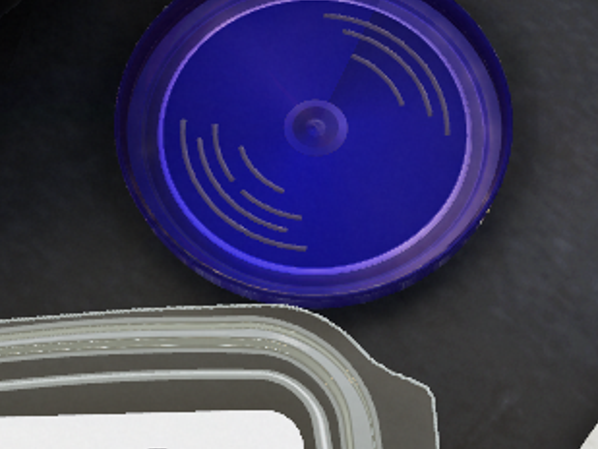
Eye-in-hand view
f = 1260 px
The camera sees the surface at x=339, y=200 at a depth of 271 millimeters.
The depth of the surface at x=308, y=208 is 270 millimeters.
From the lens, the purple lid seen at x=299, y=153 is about 275 millimeters away.
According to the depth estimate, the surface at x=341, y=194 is 271 millimeters from the camera.
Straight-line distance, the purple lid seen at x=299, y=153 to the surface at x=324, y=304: 36 millimeters.
